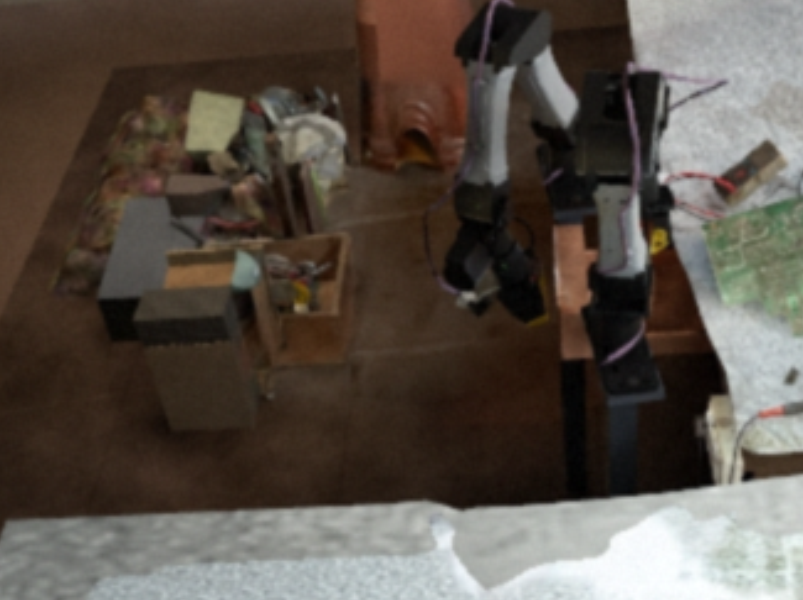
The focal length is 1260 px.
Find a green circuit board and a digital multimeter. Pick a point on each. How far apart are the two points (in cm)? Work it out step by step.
Green circuit board: at (801, 228), depth ~ 185.6 cm
Digital multimeter: at (769, 164), depth ~ 197.3 cm
Offset across the image ~ 12.0 cm
Depth offset = 197.3 - 185.6 = 11.7 cm
Distance = sqrt(offset across the image**2 + depth offset**2) = sqrt(12.0**2 + 11.7**2) = 16.8 cm
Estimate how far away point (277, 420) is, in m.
2.933
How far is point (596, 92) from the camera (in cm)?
150.3
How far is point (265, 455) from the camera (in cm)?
285.4
